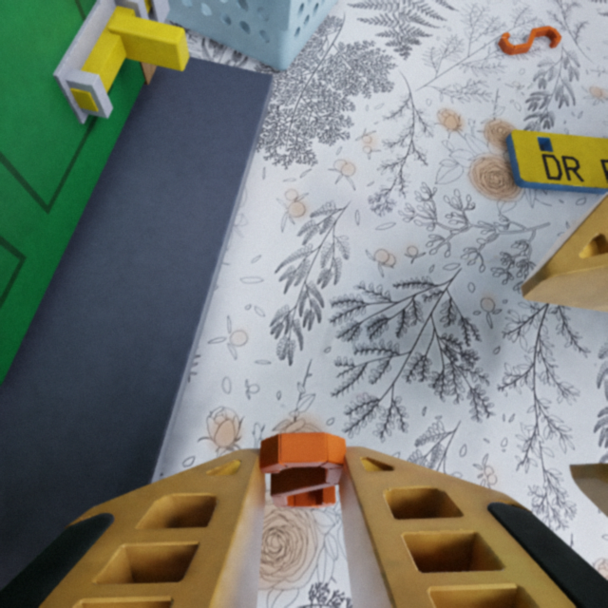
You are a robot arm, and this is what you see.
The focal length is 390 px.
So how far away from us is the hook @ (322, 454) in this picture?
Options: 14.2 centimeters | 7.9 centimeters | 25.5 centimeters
7.9 centimeters
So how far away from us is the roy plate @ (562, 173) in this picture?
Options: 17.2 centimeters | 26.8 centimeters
26.8 centimeters
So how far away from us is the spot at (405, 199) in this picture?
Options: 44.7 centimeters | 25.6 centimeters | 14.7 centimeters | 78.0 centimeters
25.6 centimeters
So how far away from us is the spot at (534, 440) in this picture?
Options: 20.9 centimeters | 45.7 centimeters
20.9 centimeters
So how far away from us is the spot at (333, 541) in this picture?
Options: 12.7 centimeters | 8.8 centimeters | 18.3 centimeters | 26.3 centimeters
18.3 centimeters
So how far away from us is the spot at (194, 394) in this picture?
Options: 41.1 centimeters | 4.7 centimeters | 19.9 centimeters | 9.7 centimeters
19.9 centimeters
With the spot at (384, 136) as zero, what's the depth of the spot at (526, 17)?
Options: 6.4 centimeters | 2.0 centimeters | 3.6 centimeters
6.4 centimeters
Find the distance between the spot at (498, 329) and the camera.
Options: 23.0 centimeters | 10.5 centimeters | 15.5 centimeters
23.0 centimeters
